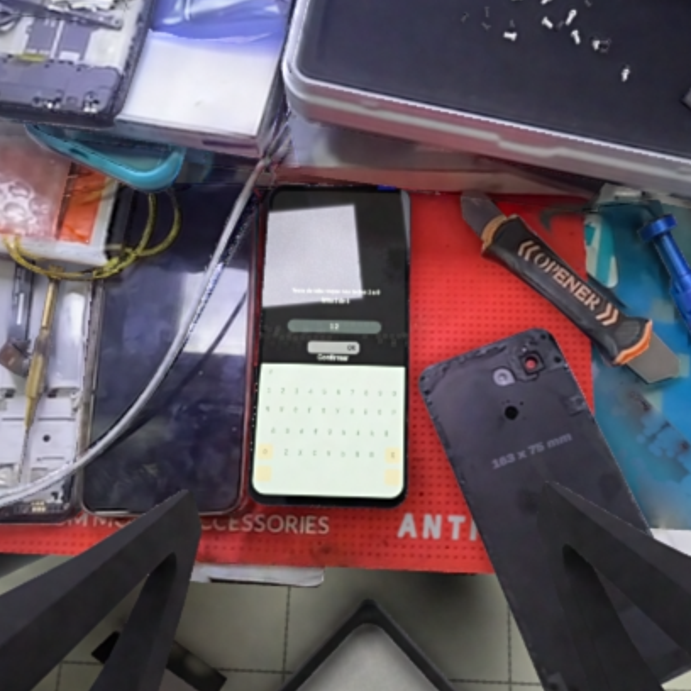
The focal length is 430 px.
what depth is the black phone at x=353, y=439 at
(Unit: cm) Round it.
20 cm

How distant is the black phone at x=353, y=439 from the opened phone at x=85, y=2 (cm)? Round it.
21 cm

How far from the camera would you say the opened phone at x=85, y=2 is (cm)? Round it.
19 cm

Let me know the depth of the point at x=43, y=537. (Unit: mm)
210 mm

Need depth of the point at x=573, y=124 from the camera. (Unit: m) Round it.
0.18 m

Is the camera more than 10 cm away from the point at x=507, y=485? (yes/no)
Yes

